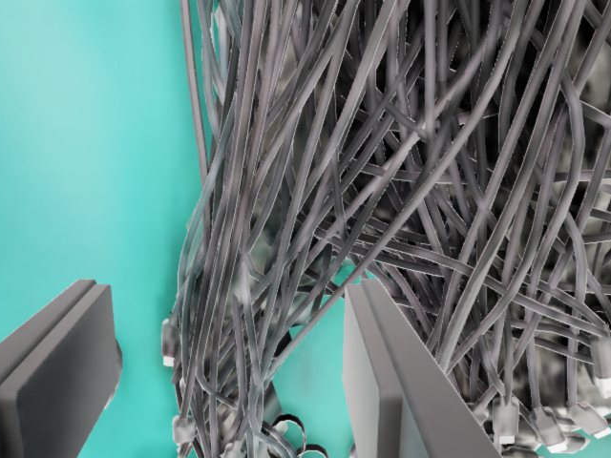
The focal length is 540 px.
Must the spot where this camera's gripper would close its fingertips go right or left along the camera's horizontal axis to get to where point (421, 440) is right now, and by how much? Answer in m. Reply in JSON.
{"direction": "right", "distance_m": 0.029}

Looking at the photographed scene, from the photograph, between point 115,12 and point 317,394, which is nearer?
point 115,12

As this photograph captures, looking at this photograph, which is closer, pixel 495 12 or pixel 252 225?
pixel 495 12

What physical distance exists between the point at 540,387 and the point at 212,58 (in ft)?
0.632

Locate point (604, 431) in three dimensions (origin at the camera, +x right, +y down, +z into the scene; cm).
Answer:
(13.5, 9.1, 25.0)

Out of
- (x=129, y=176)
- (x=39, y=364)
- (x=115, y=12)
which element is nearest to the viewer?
(x=39, y=364)

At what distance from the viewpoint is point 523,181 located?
173 mm

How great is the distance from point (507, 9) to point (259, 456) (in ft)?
0.755

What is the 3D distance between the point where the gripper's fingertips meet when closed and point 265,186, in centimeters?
10.5

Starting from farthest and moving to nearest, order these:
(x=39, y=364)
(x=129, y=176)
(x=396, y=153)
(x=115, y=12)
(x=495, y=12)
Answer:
(x=129, y=176) > (x=115, y=12) > (x=396, y=153) > (x=495, y=12) > (x=39, y=364)

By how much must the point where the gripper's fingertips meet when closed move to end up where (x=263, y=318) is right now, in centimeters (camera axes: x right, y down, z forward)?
(-0.2, 1.6, 11.4)

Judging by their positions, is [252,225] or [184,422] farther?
[184,422]

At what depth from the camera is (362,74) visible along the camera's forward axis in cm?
17.1

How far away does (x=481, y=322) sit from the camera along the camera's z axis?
0.210 m

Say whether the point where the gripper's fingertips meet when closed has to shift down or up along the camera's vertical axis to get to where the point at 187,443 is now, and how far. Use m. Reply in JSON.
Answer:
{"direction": "down", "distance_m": 0.082}

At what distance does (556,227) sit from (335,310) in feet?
0.355

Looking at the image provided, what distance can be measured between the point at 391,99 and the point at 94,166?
131mm

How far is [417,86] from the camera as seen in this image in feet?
0.591

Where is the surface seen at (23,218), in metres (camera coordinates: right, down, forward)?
(-0.127, -0.005, 0.238)

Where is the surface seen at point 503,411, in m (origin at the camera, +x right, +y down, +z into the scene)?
(0.083, 0.077, 0.231)

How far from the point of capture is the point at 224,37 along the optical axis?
0.202 meters

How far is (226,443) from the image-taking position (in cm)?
26.9

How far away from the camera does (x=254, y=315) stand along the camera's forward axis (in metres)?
0.238

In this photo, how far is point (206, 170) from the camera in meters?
0.207

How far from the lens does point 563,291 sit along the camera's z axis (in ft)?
0.690

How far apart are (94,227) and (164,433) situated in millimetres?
117

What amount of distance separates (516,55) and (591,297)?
4.15 inches
